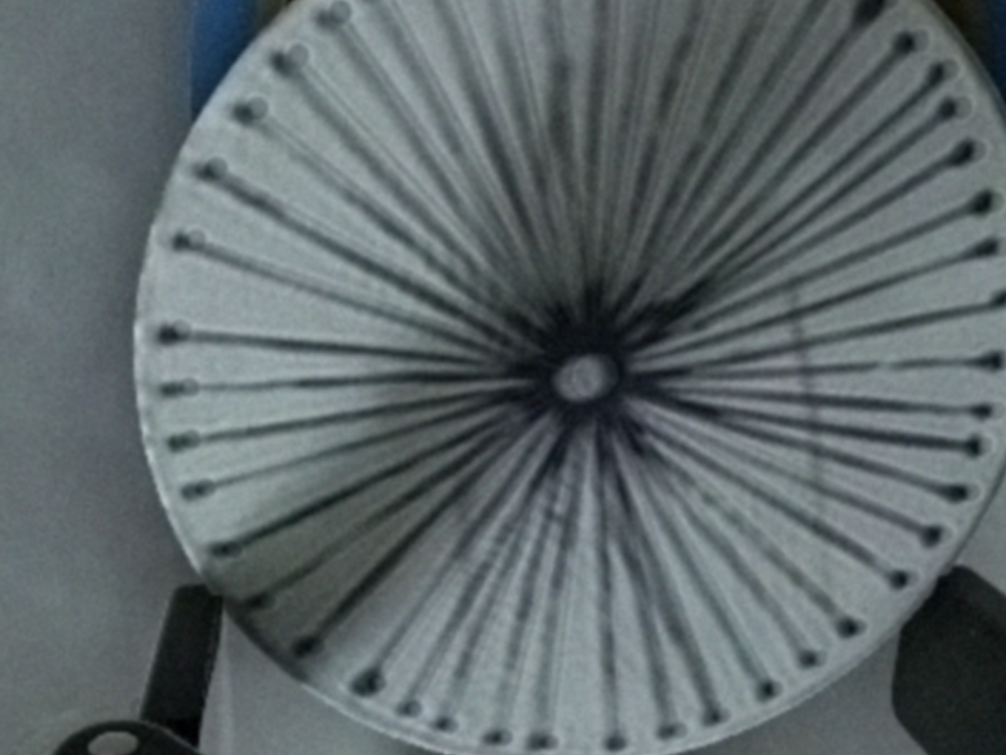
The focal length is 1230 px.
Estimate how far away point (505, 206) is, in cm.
13.2
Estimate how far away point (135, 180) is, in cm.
16.4
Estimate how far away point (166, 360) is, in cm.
13.6
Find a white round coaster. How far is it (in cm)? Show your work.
Position in the image: (557, 462)
Edges: (280, 11), (897, 628)
Size in the image = √((897 − 280)² + (628 − 11)²) = 873 px
Real size ≈ 10.1 cm
Distance = focal length × real size / size in the image = 1230 × 10.1 / 873 = 14.2 cm
